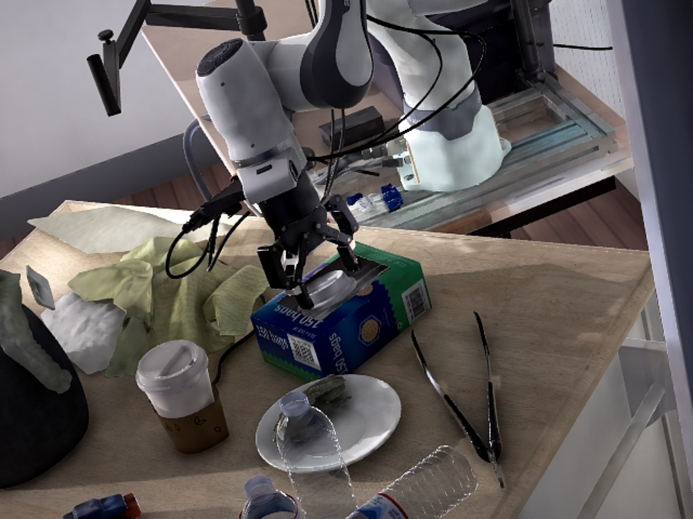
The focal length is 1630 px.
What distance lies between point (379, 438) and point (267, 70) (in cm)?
47.8

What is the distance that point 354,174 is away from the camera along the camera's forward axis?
2.700 metres

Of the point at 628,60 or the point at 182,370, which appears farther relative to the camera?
the point at 182,370

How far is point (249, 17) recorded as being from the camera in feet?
8.470

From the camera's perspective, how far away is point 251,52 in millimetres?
1987

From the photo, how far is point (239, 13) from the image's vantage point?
102.06 inches

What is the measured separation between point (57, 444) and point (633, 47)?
101.8cm

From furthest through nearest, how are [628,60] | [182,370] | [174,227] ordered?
[174,227] > [182,370] > [628,60]

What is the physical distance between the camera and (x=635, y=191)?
155.25 inches

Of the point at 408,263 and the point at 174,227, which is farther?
the point at 174,227

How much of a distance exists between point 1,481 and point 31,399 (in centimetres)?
11.5

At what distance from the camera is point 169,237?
2.441 metres

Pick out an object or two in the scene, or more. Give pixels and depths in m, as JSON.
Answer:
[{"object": "grey-green cloth", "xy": [18, 349], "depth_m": 1.995}, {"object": "standing water bottle", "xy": [321, 473], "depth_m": 1.739}]

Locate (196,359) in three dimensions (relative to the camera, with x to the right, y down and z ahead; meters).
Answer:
(-0.181, 0.121, 1.964)

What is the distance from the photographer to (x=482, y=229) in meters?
2.571

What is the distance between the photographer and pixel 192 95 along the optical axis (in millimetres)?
3163

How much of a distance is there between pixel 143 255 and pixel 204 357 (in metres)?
0.416

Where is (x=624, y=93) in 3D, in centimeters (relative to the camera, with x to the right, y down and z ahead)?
(24.2, -14.5, 141.7)
